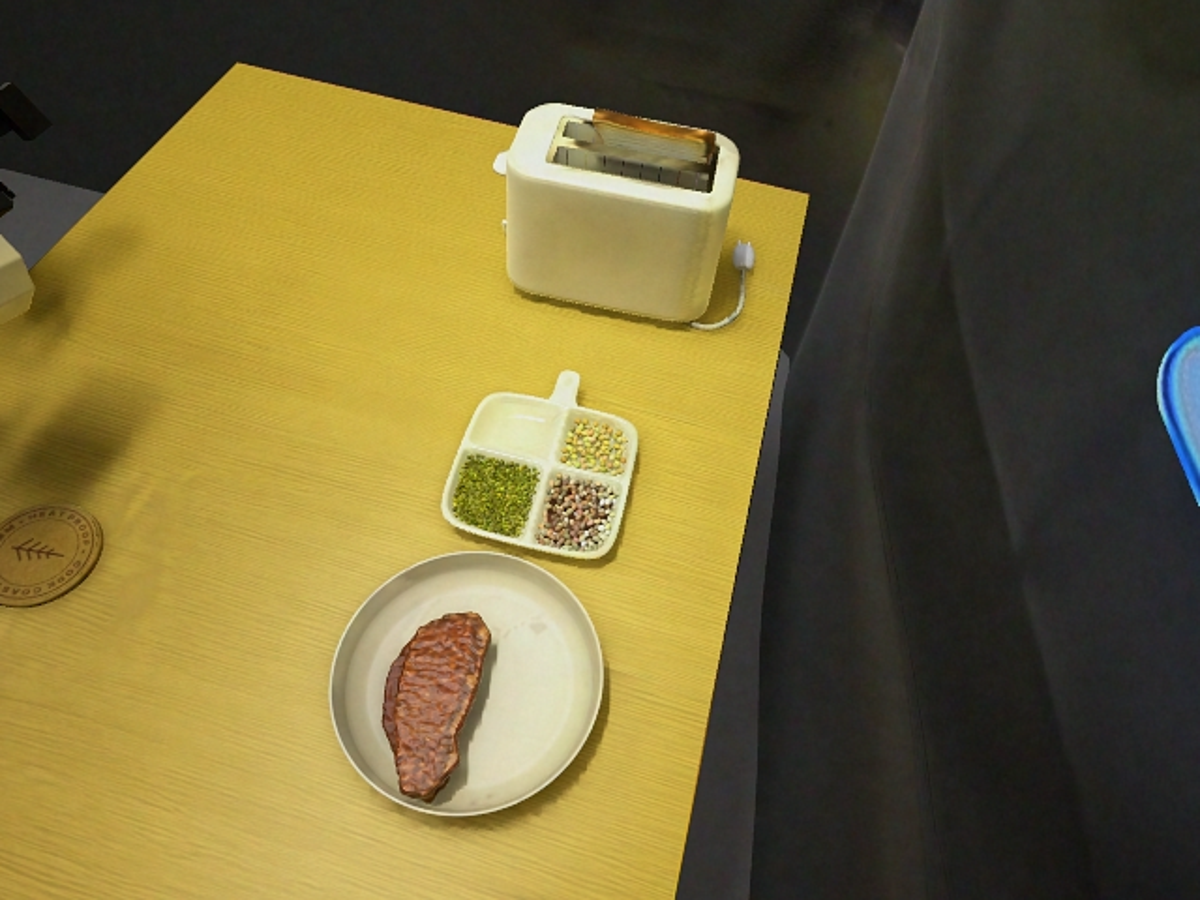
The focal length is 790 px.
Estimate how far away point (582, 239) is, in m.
0.797
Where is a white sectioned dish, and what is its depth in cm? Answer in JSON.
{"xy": [546, 432], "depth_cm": 78.3}
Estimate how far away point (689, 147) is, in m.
0.770
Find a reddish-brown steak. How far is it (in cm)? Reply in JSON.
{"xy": [430, 677], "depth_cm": 61.0}
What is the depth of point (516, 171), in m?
0.756
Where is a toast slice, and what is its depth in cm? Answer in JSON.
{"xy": [647, 134], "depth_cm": 76.7}
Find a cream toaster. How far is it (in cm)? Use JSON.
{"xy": [647, 205], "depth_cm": 74.9}
